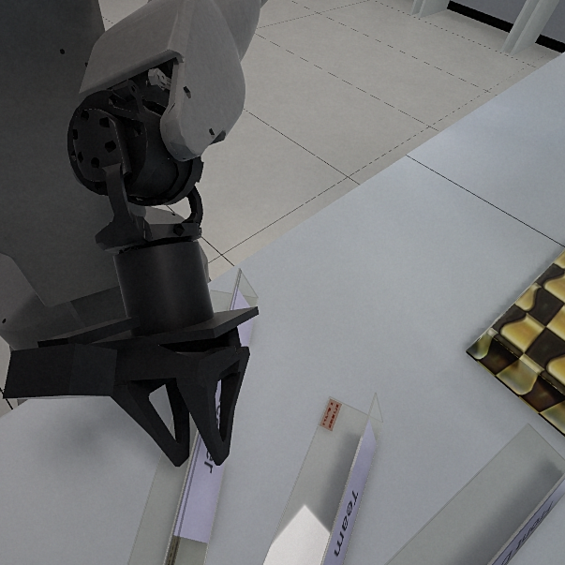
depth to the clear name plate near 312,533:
0.283 m
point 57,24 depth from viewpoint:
0.318 m
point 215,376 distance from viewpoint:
0.229 m
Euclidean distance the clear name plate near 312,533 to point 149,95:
0.357 m
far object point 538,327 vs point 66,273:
point 66,273
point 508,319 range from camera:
0.381 m
